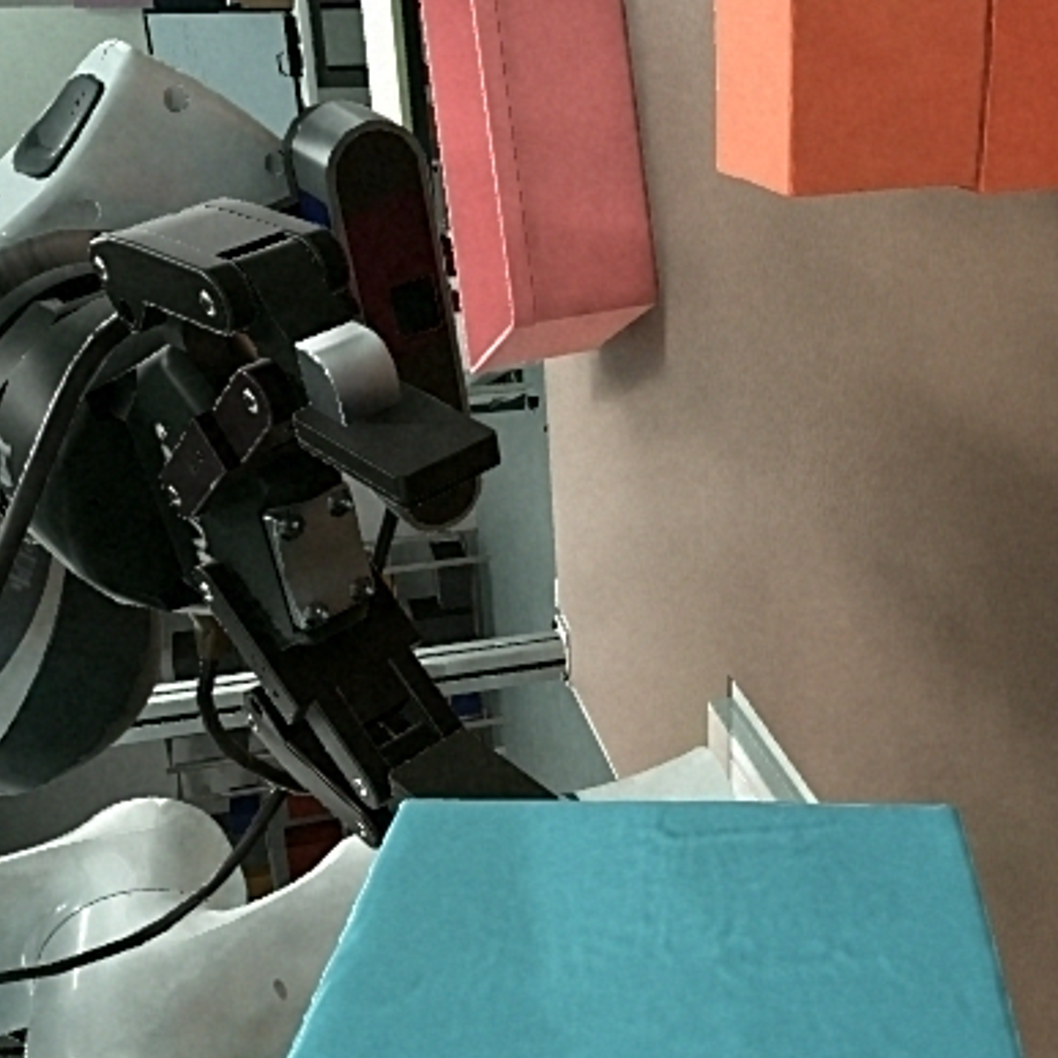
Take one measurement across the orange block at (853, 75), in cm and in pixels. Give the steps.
True size ≈ 8.0 cm
Edges: (716, 75), (983, 75)
Size in pixels = 983 - 716 = 267 px
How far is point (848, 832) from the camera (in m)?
0.146
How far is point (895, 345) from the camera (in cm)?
61.9
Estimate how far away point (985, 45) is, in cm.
39.3
